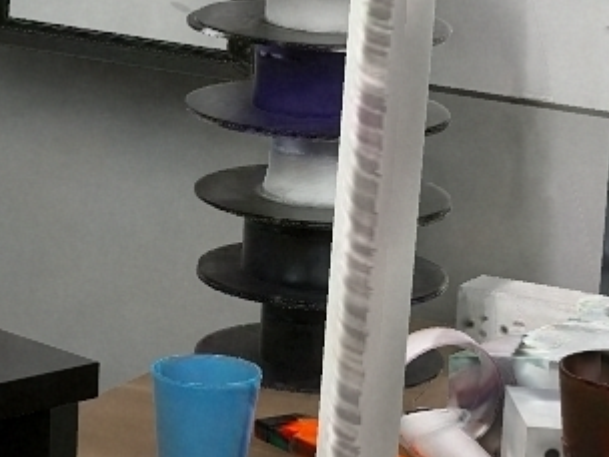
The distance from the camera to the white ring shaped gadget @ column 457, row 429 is 235 cm.
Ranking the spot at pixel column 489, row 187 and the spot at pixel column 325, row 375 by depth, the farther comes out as the spot at pixel column 489, row 187.
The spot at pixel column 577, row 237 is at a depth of 278 cm.
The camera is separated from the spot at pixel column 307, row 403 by 256 cm.
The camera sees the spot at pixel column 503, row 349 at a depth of 245 cm.
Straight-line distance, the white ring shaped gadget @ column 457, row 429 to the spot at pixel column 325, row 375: 102 cm.
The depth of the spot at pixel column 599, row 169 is 275 cm.
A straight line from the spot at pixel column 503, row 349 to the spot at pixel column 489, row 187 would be 37 cm long.
